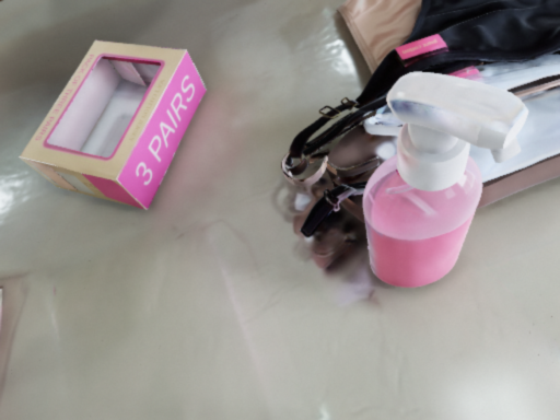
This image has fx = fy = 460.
Relative to the camera, point 479,146 sits at a depth of 14.4 centimeters.
The z-distance from the camera to the pink spray bottle at 400,220 is 20.1 centimeters.
Measured from the camera, point 524,8 is 30.7 centimeters away.
In camera coordinates, point 154,79 has a depth of 35.0 centimeters.
The estimated depth of point 493,3 from the camera is 31.0 centimeters.
Comparing point 392,260 and point 467,63, the more distant object is point 467,63.
As the crow flies, the pink spray bottle at 400,220 to point 392,260 is 4.9 centimeters.
The vector from point 467,63 to point 479,146 has a length of 17.3 centimeters.
